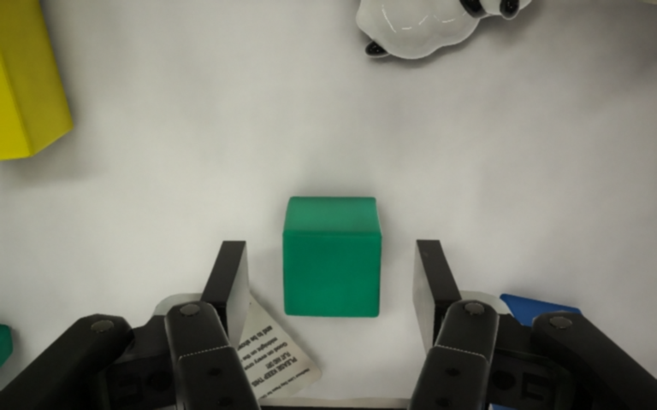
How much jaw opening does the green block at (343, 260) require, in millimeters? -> Close to 29 millimeters.
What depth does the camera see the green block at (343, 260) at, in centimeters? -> Roughly 18.4 centimeters from the viewpoint.
